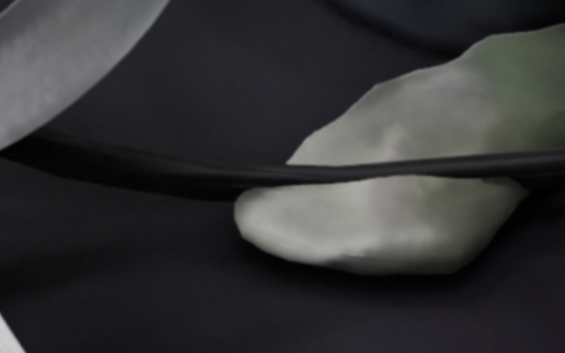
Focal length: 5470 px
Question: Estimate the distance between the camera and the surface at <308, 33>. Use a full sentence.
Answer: The surface at <308, 33> has a depth from the camera of 47.3 inches.

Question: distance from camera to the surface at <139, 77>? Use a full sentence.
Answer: Looking through the camera, the surface at <139, 77> is about 46.5 inches away.

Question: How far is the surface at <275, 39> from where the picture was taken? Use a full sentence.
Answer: From the lens, the surface at <275, 39> is about 47.2 inches away.

